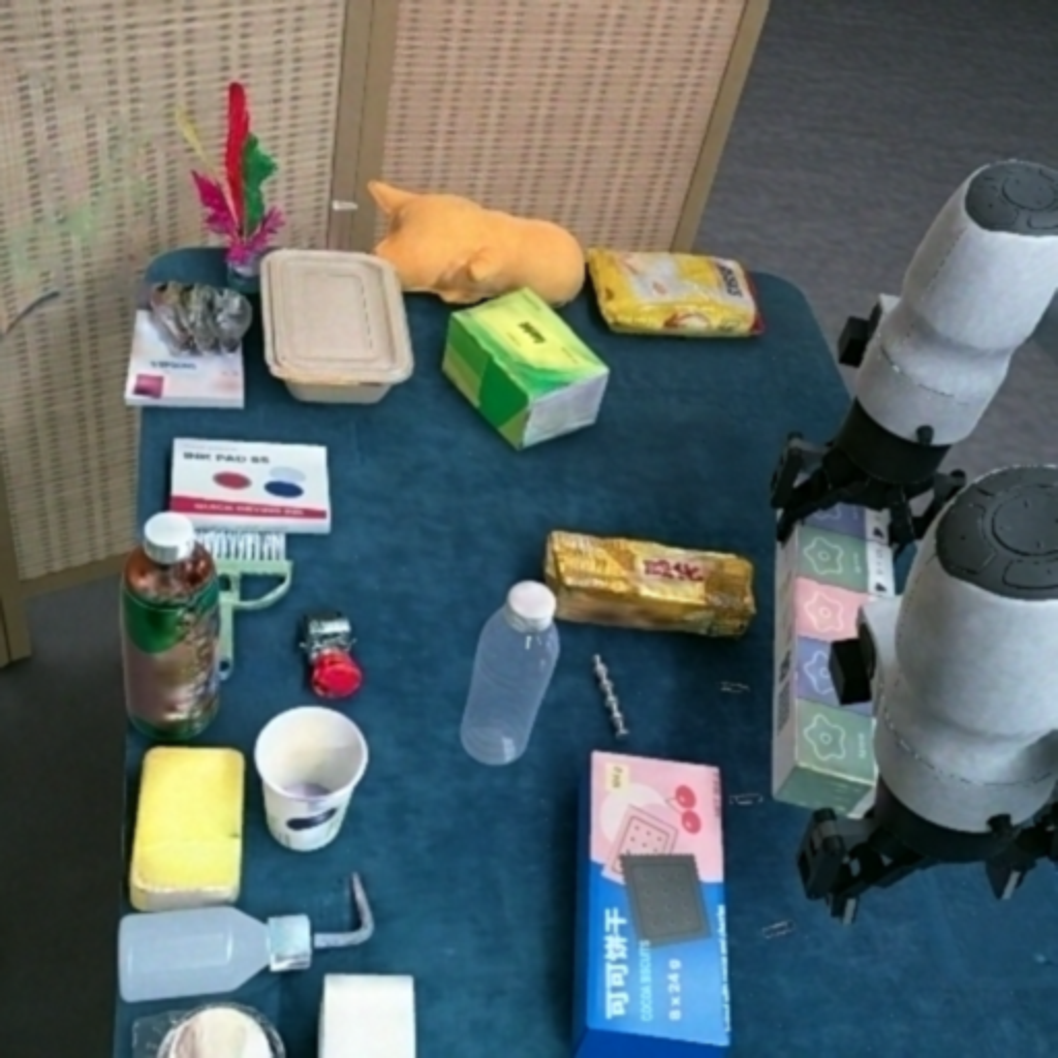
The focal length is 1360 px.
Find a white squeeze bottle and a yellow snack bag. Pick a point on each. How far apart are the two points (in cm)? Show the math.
White squeeze bottle: at (153, 945), depth ≈ 84.3 cm
Yellow snack bag: at (627, 302), depth ≈ 139.4 cm
Gap in the image plane ≈ 59.1 cm
Depth gap = 139.4 − 84.3 = 55.1 cm
Distance = √(gap in the image plane² + depth gap²) = √(59.1² + 55.1²) = 80.8 cm
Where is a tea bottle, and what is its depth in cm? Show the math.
Position in the image: (176, 625)
Edge pixels: (122, 639), (221, 639)
Apparent size = 221 − 122 = 99 px
Physical size ≈ 6.5 cm
Distance from the camera = focal length × physical size ÷ apparent size = 1360 × 6.5 ÷ 99 = 89.3 cm
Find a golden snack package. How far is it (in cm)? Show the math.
Position in the image: (697, 604)
Edge pixels: (543, 574), (753, 598)
Apparent size = √((753 − 543)² + (598 − 574)²) = 211 px
Physical size ≈ 17.6 cm
Distance from the camera = focal length × physical size ÷ apparent size = 1360 × 17.6 ÷ 211 = 113.4 cm
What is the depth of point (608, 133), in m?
1.72
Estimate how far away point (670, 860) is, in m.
0.95
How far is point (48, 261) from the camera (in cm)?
153.7
